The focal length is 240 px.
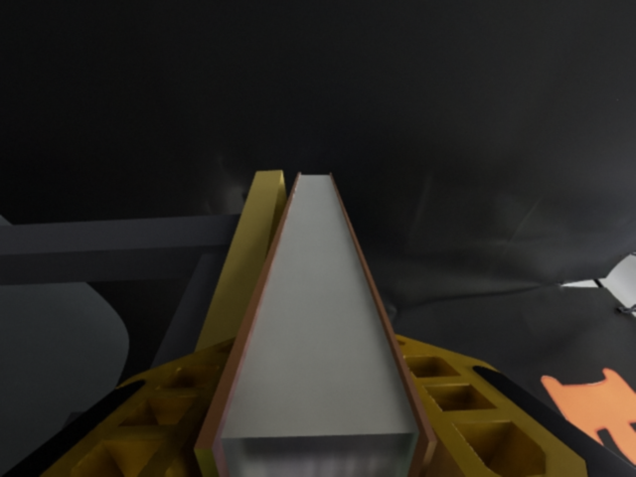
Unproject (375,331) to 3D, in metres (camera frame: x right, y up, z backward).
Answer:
(0.014, -0.023, -0.061)

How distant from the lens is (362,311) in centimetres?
6.7

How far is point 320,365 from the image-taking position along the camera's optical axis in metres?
0.052

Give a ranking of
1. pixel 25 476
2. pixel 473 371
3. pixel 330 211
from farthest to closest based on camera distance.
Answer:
pixel 330 211 > pixel 473 371 > pixel 25 476

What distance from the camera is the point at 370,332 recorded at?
0.060 meters

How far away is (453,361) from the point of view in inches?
2.54

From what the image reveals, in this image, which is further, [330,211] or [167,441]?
[330,211]

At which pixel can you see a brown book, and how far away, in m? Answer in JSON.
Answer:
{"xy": [309, 301], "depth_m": 0.071}

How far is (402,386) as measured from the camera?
0.156ft

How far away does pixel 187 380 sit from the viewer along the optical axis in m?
0.067

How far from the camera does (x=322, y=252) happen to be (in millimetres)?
100

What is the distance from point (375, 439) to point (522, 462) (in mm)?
27

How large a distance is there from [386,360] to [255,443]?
29 millimetres

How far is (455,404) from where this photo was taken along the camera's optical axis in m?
0.058

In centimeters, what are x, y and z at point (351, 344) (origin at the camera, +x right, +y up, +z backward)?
(0.8, -2.5, -5.7)

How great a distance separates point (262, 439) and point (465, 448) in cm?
3.3

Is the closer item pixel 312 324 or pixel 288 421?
pixel 288 421

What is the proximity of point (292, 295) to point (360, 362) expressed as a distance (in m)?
0.029
